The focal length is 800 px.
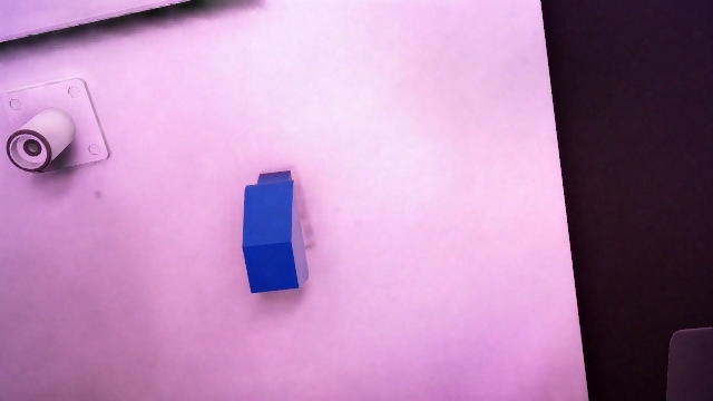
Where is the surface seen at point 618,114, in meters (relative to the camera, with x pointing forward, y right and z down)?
(0.173, 0.056, -0.019)

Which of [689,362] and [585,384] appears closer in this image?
[689,362]

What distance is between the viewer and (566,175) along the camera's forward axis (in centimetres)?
17.8

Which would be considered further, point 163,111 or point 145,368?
point 145,368

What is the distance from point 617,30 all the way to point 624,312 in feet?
0.221

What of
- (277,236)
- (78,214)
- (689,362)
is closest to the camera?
(689,362)

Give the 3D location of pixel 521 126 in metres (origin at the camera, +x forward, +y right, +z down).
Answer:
(0.167, 0.034, -0.015)

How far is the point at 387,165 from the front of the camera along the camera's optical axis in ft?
0.558

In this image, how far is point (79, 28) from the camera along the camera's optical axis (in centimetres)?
15.9

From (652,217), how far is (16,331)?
0.484 ft

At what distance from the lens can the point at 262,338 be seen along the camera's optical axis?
0.611 feet

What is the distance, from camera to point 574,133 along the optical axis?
174 millimetres

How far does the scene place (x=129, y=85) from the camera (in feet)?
0.535

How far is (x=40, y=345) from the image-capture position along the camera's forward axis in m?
0.186

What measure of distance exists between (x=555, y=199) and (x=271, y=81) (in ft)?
0.215

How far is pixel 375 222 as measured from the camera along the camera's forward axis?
17.5 centimetres
